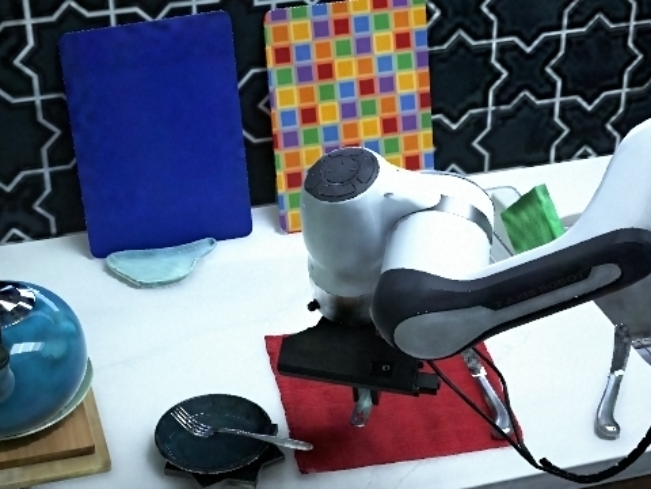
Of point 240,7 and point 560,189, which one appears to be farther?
point 560,189

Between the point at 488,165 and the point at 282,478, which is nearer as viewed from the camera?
the point at 282,478

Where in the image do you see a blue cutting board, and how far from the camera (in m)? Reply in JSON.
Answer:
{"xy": [152, 128], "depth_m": 1.844}

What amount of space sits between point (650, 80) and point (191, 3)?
72.3cm

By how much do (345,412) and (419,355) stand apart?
375mm

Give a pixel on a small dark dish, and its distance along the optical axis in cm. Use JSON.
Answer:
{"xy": [243, 450], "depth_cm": 150.4}

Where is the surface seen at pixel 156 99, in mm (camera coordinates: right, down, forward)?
(-225, -193, 1835)

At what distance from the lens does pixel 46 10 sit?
5.771ft

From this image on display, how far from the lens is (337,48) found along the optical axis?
1.88 metres

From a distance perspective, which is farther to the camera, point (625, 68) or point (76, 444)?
point (625, 68)

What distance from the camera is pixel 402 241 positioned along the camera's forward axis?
4.055 feet

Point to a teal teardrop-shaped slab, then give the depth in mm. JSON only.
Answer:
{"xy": [152, 262], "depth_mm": 1855}

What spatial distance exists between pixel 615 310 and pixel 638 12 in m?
0.44

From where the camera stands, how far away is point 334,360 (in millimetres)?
1327

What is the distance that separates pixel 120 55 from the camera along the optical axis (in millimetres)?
1805

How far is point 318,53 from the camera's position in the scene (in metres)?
1.88

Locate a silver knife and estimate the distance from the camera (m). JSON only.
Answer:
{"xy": [605, 406], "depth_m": 1.570}

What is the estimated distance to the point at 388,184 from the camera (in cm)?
123.8

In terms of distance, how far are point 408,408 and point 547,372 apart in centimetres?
18.3

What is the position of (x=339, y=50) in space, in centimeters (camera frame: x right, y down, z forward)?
(1.9, -26.4, 188.5)

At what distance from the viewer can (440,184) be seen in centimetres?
126.2
